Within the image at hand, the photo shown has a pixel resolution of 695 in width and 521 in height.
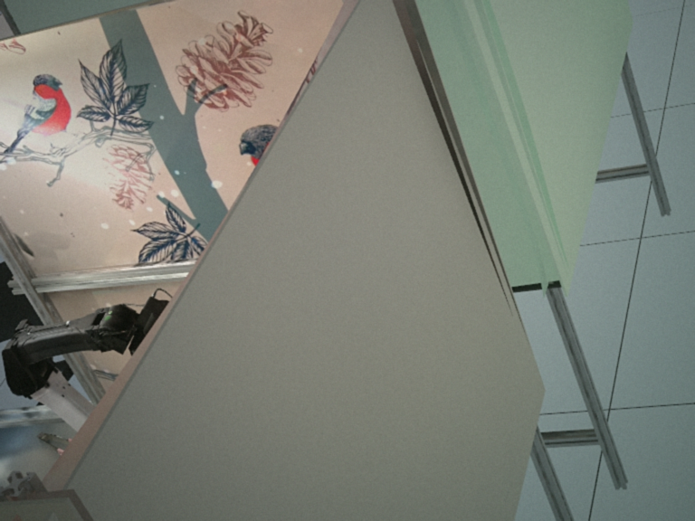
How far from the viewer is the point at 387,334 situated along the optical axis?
2.08 metres

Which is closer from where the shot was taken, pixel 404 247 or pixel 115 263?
pixel 404 247

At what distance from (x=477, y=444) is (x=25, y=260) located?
1162mm

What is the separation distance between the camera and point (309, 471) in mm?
1791

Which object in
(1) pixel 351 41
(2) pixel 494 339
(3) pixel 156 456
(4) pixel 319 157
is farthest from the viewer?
(2) pixel 494 339

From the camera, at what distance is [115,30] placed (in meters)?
2.51

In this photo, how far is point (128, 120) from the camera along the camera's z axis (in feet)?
8.62

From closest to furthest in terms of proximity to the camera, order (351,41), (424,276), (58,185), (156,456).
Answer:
(156,456)
(351,41)
(424,276)
(58,185)

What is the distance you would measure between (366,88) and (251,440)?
27.47 inches

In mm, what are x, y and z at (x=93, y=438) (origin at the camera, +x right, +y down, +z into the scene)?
(-267, 187, 1384)

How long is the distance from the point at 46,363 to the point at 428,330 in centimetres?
87.5

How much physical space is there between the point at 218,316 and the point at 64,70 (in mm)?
1141

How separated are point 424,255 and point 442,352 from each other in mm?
171

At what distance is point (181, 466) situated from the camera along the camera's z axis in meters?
1.52

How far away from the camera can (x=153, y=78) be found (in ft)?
8.36

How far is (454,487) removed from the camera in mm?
2253

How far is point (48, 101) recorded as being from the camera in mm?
2660

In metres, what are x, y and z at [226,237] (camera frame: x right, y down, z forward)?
(-0.153, -0.029, 1.669)

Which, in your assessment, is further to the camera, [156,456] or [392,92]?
[392,92]

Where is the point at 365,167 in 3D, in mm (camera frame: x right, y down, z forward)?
(28, -146, 2077)

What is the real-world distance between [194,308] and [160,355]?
0.10 meters

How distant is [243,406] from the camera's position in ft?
5.44

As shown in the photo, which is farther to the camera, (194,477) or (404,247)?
(404,247)
